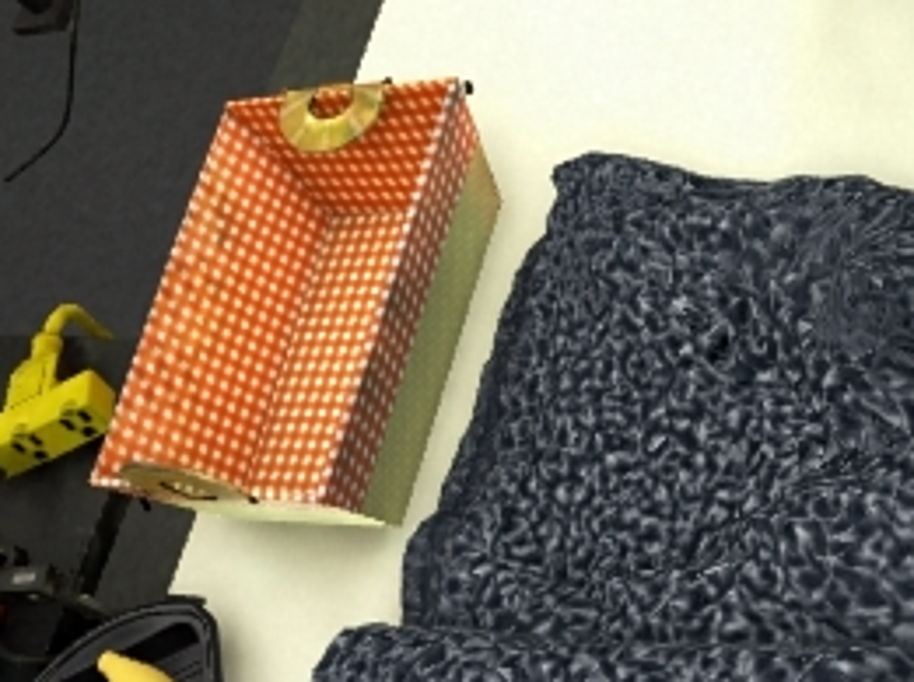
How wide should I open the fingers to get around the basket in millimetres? approx. 187 mm
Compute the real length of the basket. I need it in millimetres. approx. 271 mm
